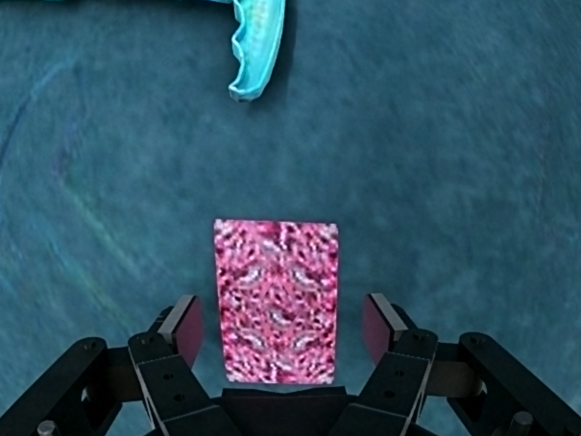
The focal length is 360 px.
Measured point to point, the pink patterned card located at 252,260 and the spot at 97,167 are 8.9 centimetres apart.
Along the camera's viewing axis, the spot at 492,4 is 14.6 centimetres out.
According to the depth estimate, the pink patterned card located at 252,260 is 16.4 centimetres from the camera.
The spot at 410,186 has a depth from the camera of 16.1 centimetres.
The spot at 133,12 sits 14.4 centimetres from the camera.
